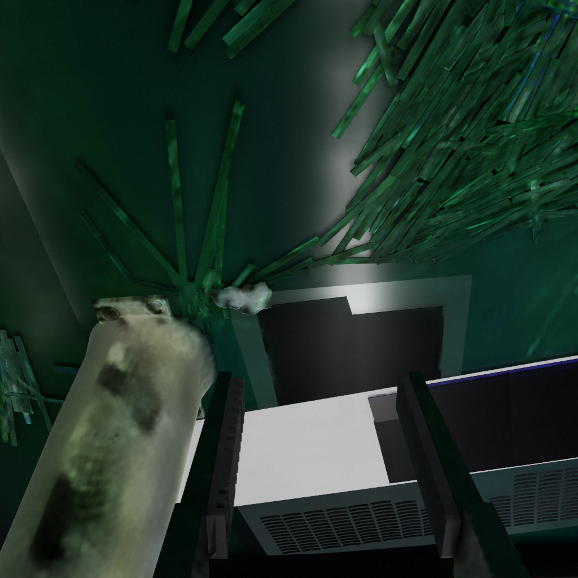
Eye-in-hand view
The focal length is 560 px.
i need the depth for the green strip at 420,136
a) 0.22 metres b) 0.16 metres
a

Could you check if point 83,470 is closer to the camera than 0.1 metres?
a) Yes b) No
b

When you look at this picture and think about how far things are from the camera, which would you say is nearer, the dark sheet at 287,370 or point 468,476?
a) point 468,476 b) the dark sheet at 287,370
a

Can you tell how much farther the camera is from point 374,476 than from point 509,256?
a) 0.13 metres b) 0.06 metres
a

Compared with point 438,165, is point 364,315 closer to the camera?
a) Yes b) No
b

